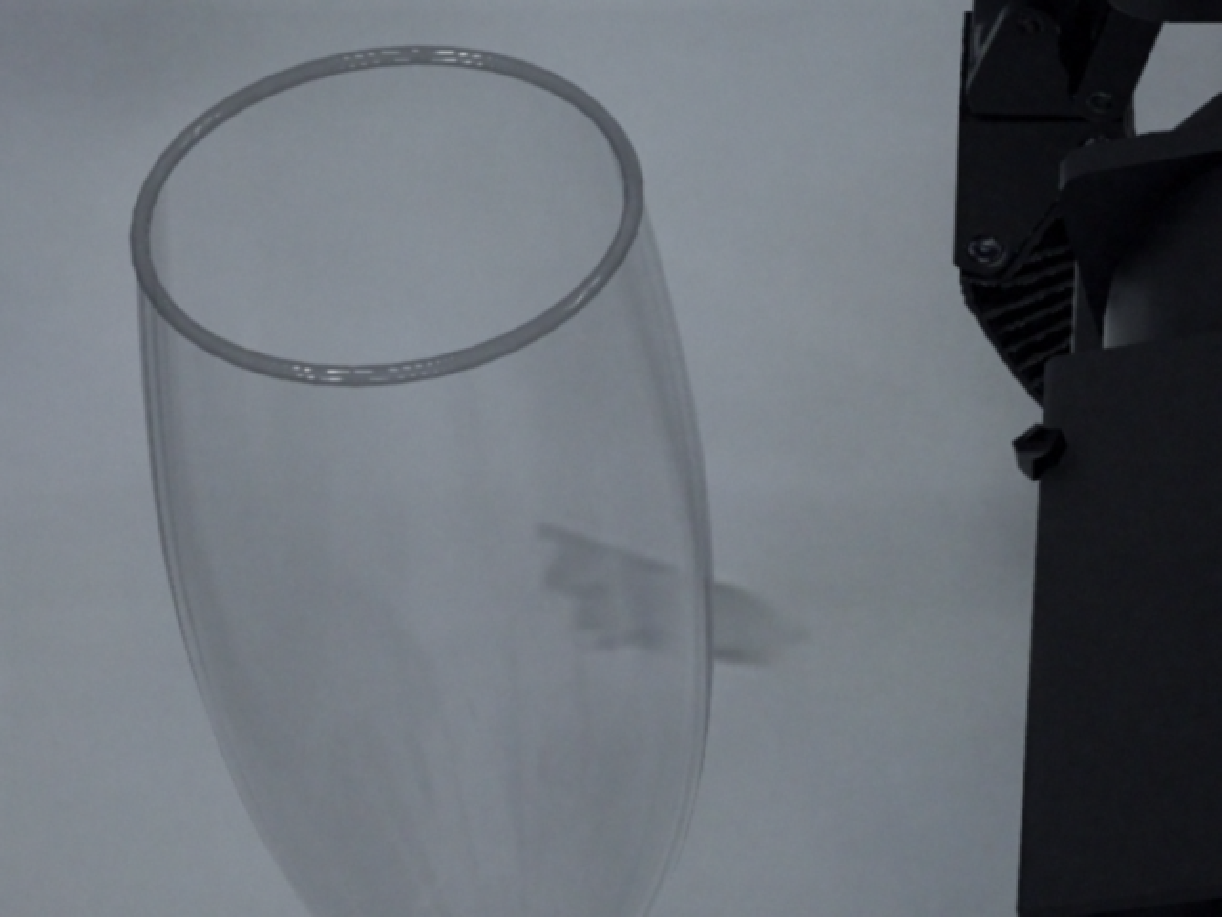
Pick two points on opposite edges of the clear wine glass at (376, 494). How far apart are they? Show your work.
Actual size ~ 6.0 cm
Opposite edges: (156, 517), (706, 462)
Apparent size = sqrt((706 - 156)**2 + (517 - 462)**2) = 553 px
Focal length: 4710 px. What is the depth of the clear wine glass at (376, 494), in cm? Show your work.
Depth = focal length * actual size / apparent size = 4710 * 6.0 / 553 = 51.1 cm
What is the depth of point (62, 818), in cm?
73.0
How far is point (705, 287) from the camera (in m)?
0.809
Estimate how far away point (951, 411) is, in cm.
78.1
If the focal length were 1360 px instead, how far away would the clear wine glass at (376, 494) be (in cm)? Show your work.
Depth = focal length * actual size / apparent size = 1360 * 6.0 / 553 = 14.8 cm
